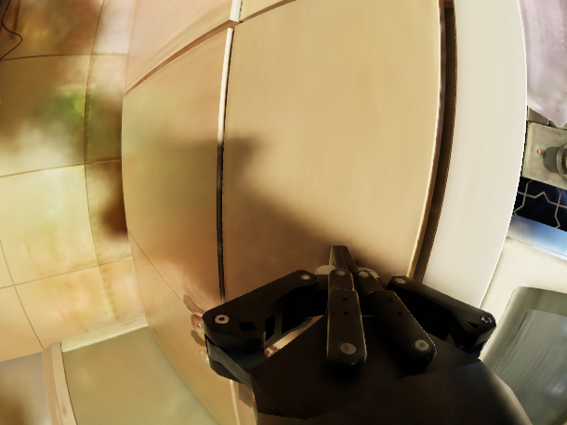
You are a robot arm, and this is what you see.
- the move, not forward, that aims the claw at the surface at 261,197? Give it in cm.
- left: 5.7 centimetres and up: 2.9 centimetres
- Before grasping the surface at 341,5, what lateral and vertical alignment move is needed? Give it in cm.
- right: 0.4 centimetres and up: 17.8 centimetres
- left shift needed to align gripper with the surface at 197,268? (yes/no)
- yes
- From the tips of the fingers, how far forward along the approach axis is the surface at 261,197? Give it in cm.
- 5.8 centimetres
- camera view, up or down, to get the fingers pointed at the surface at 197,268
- down
